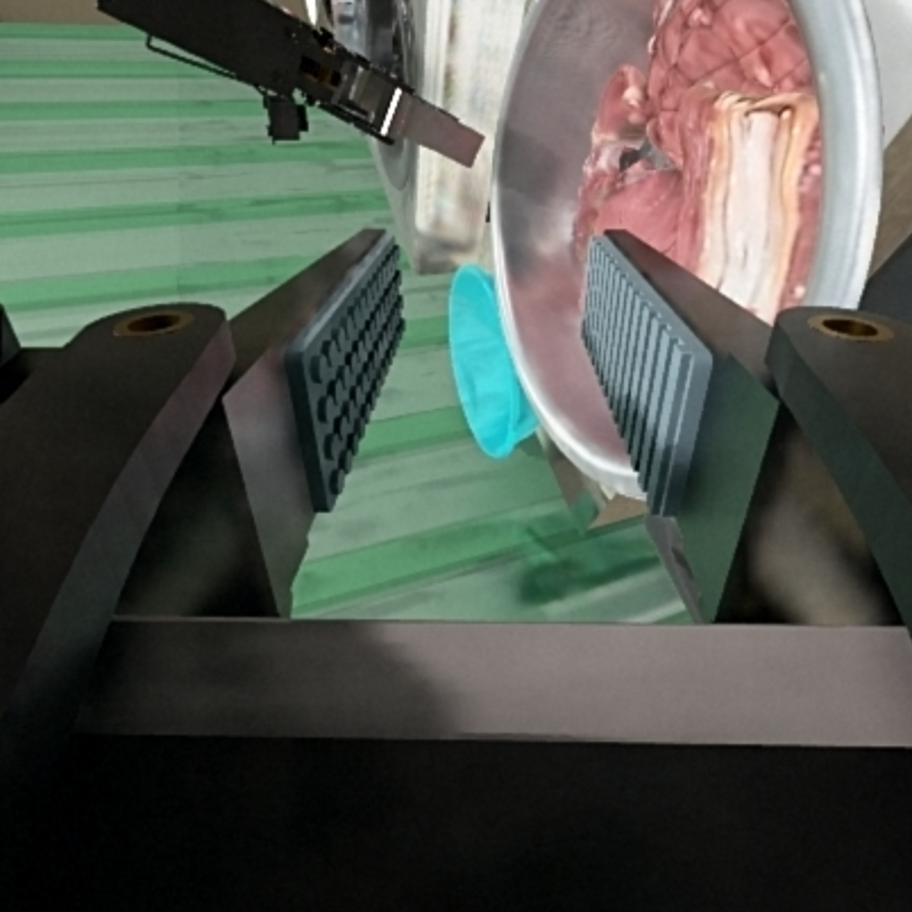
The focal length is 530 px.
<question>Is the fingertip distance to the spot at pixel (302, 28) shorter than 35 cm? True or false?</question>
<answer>True.</answer>
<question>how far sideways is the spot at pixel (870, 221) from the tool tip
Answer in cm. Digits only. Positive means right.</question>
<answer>+11.8</answer>
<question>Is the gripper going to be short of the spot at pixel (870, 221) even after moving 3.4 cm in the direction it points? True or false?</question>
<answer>True.</answer>
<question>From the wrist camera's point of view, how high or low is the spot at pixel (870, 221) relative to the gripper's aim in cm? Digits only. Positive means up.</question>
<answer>+0.2</answer>
